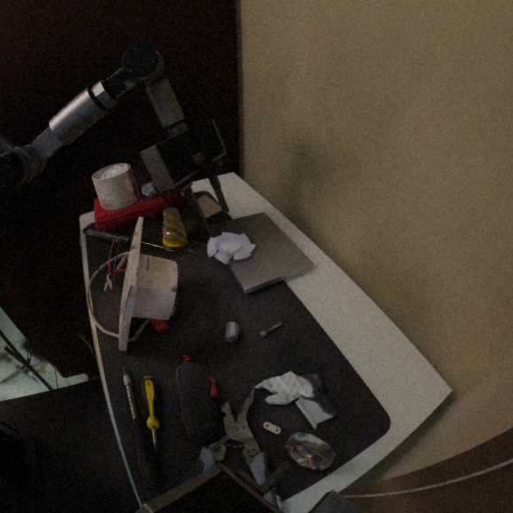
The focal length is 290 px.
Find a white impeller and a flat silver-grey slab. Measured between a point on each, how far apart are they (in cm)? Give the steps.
White impeller: at (224, 253), depth ≈ 56.4 cm
Flat silver-grey slab: at (272, 250), depth ≈ 57.6 cm
Difference in the image plane ≈ 9.4 cm
Depth difference = 57.6 − 56.4 = 1.2 cm
Distance = √(difference in the image plane² + depth difference²) = √(9.4² + 1.2²) = 9.5 cm
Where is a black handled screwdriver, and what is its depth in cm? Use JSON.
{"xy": [150, 473], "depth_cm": 27.7}
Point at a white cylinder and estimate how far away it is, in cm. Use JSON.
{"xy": [123, 187], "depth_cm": 64.5}
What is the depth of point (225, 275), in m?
0.552
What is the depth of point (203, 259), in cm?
58.8
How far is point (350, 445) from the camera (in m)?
0.303
